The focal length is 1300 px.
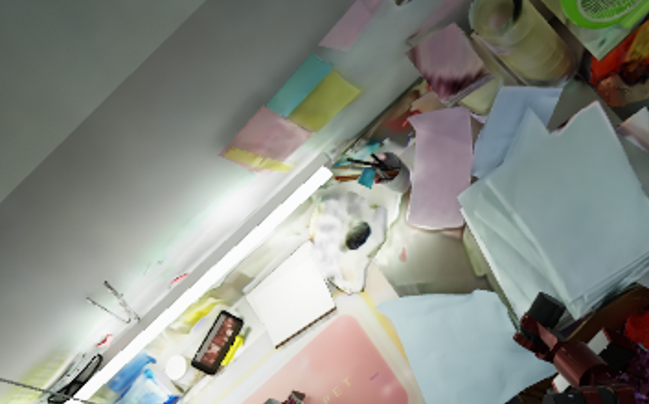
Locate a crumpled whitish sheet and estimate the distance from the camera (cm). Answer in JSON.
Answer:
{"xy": [344, 267], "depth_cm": 291.7}

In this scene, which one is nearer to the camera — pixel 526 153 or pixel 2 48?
pixel 2 48

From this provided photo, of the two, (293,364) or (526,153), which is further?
(293,364)

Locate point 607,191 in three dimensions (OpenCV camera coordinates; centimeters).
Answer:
(56.8, -2.0, 261.7)

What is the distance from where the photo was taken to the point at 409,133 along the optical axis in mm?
2916

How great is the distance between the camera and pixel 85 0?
2166 millimetres

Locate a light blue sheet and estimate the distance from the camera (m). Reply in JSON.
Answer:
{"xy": [466, 381], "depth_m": 2.709}

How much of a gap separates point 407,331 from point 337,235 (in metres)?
0.275

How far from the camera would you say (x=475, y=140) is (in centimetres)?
287.8

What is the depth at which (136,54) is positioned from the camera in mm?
2317

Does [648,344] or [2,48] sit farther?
[648,344]

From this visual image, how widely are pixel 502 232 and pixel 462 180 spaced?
181mm

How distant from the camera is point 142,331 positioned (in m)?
2.910

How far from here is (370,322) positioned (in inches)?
112.93

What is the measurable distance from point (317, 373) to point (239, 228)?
0.370 m

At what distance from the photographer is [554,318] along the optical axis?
7.911 feet

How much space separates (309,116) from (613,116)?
2.084ft

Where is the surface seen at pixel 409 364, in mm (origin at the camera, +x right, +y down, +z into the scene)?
(182, 350, 2790)

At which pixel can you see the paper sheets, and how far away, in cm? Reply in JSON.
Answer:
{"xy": [548, 212], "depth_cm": 266.9}

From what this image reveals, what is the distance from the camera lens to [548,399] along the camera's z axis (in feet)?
7.033
